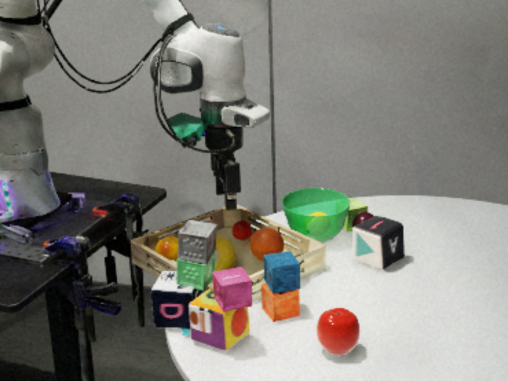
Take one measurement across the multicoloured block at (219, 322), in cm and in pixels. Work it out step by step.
Real size: about 11.3 cm
Endpoints: (188, 306), (243, 336)
Size in pixels = sqrt((243 - 188)^2 + (336 - 306)^2) = 63 px
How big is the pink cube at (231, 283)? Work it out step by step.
Real size: about 7.0 cm
Endpoints: (229, 269), (236, 309)
Size in pixels = sqrt((236 - 229)^2 + (309 - 269)^2) = 41 px
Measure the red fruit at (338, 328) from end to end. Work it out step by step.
Real size: about 7.8 cm
Endpoints: (338, 308), (338, 354)
Size in pixels = 354 - 308 = 46 px
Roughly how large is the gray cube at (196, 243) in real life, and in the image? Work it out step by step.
Real size: about 7.6 cm
Endpoints: (194, 262), (200, 221)
Size in pixels = sqrt((200 - 194)^2 + (262 - 221)^2) = 41 px
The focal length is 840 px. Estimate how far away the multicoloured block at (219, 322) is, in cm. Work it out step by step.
Depth = focal length * real size / size in pixels = 840 * 11.3 / 63 = 150.7 cm
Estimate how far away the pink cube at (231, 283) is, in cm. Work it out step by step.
Depth = focal length * real size / size in pixels = 840 * 7.0 / 41 = 143.4 cm
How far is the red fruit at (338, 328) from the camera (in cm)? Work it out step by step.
Depth = focal length * real size / size in pixels = 840 * 7.8 / 46 = 142.4 cm
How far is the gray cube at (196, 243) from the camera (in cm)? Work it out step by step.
Depth = focal length * real size / size in pixels = 840 * 7.6 / 41 = 155.7 cm
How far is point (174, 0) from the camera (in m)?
1.630
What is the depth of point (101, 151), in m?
2.981
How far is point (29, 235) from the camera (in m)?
1.738
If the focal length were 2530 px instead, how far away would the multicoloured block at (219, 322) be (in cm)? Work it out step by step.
Depth = focal length * real size / size in pixels = 2530 * 11.3 / 63 = 453.8 cm
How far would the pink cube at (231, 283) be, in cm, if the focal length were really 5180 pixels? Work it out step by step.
Depth = focal length * real size / size in pixels = 5180 * 7.0 / 41 = 884.4 cm
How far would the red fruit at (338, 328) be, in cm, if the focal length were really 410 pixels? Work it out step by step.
Depth = focal length * real size / size in pixels = 410 * 7.8 / 46 = 69.5 cm
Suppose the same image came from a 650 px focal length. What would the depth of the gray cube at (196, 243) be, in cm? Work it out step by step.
Depth = focal length * real size / size in pixels = 650 * 7.6 / 41 = 120.5 cm
